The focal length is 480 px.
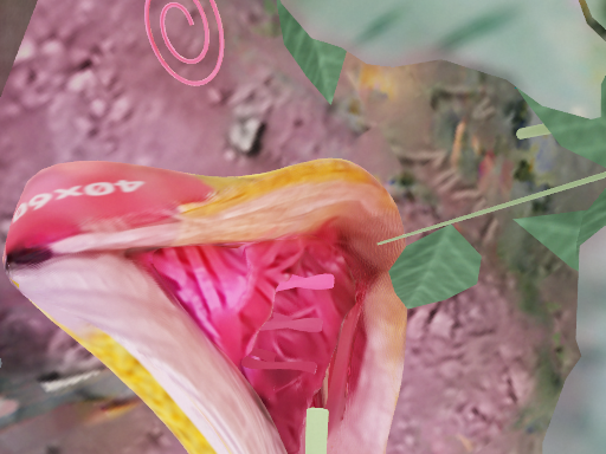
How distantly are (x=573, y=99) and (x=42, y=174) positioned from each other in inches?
12.35

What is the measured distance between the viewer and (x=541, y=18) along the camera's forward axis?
191 mm

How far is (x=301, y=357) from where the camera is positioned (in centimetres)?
44.3

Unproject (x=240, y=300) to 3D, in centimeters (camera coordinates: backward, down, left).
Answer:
(-38.3, 6.0, 5.0)

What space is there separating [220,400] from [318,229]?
0.734 ft

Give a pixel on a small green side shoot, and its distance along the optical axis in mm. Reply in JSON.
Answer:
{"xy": [320, 436], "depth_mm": 90}

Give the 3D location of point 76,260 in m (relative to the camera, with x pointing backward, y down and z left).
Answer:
(-0.285, 0.020, 0.136)

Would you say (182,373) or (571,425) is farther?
(182,373)

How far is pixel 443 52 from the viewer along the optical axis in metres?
0.202

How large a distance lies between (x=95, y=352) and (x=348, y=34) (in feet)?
0.664

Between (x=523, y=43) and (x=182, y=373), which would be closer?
(x=523, y=43)

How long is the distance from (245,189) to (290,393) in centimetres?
24.7

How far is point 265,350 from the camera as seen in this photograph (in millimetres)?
436

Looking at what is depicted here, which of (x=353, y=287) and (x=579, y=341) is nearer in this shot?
(x=579, y=341)

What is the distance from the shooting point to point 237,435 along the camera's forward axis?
0.266 metres

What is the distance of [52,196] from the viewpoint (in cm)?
29.5

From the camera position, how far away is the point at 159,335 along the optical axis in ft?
0.902

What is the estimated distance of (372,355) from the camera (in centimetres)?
39.9
